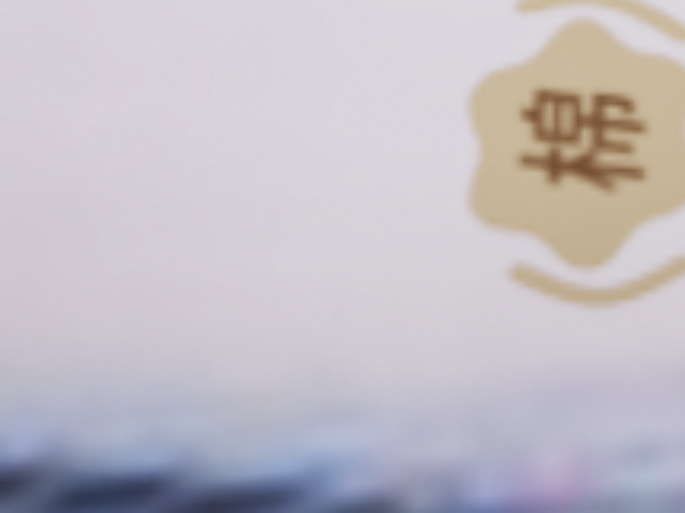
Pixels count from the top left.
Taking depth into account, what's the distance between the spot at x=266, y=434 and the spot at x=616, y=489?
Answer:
roughly 19 mm
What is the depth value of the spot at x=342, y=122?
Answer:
roughly 59 mm
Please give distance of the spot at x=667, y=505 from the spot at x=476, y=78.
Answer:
roughly 27 mm
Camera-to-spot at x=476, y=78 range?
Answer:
roughly 58 mm
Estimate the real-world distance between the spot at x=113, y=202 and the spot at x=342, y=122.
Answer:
roughly 14 mm
